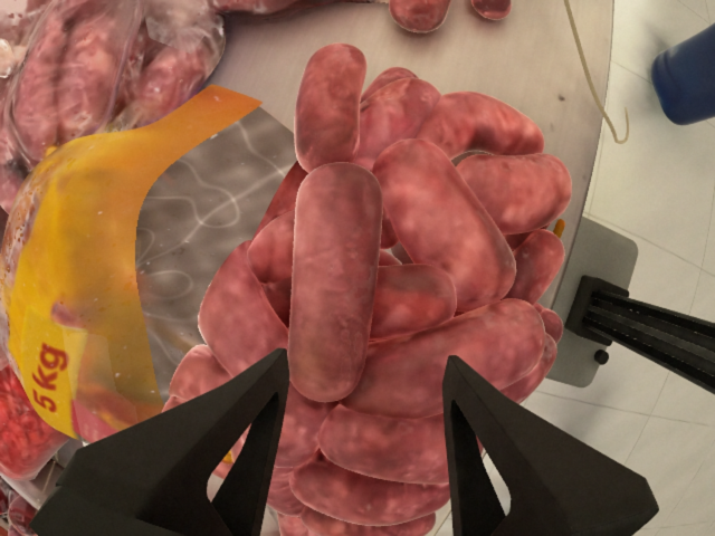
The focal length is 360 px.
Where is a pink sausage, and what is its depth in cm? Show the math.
Position in the image: (324, 275)
Opposite edges: (327, 401), (341, 162)
Apparent size = sqrt((341 - 327)^2 + (401 - 162)^2) = 239 px
True size: about 10.4 cm
Distance from the camera = focal length * true size / apparent size = 360 * 10.4 / 239 = 15.7 cm
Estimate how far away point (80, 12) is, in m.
0.15
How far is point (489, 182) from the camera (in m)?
0.18
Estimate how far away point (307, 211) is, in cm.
14.9
